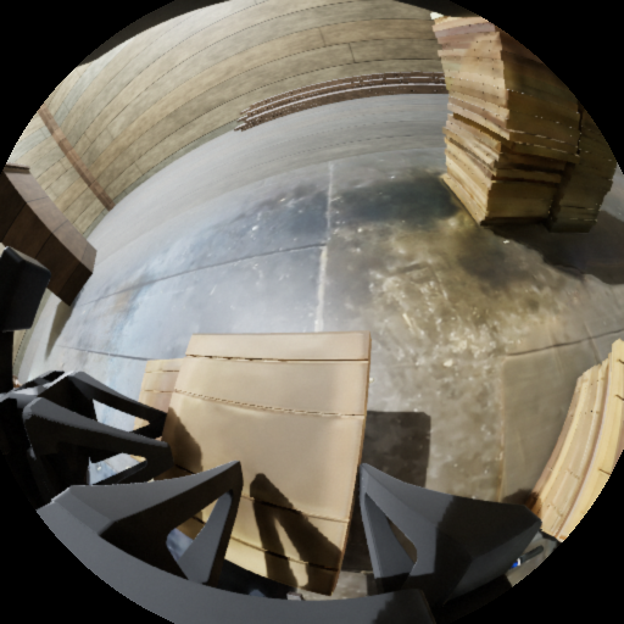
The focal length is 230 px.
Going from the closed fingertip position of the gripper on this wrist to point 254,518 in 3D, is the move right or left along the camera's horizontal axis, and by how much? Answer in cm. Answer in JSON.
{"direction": "left", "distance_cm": 2.2}

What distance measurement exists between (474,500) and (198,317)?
0.325 m

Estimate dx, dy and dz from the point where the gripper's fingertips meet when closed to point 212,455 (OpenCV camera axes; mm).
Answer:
(-49, 5, 17)

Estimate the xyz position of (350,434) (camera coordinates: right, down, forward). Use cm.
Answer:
(1.6, 5.2, 9.0)

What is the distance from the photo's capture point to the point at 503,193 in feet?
0.600

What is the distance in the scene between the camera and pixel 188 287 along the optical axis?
33.9cm

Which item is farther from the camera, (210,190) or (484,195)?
(210,190)

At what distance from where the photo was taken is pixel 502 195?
7.33 inches

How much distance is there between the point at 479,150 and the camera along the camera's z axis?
0.172m

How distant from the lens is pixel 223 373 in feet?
0.427

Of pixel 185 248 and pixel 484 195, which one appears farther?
pixel 185 248

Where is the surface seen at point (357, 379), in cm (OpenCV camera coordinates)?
(2.1, 3.1, 10.3)

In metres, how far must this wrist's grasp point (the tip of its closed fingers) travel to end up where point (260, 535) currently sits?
0.040

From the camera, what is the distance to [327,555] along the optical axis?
0.199ft

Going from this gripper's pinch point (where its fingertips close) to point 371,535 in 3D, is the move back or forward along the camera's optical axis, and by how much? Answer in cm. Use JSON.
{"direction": "back", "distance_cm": 3.0}

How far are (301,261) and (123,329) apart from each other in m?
0.365

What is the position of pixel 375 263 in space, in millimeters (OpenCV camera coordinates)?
(72, -54, 252)

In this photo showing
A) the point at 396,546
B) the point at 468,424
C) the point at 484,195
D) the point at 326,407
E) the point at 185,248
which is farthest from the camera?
the point at 185,248

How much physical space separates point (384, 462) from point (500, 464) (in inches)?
3.85

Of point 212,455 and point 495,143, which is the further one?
point 495,143

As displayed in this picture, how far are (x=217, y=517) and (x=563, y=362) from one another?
28.5cm

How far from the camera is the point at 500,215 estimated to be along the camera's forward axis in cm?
20.8

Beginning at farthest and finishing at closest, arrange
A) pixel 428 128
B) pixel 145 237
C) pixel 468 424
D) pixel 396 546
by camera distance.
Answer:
pixel 145 237 → pixel 428 128 → pixel 468 424 → pixel 396 546

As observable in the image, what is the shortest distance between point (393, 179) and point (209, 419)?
41.7cm

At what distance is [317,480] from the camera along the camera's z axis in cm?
8.3

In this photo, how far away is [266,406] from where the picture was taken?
11.0 centimetres

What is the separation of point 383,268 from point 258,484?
0.228 meters
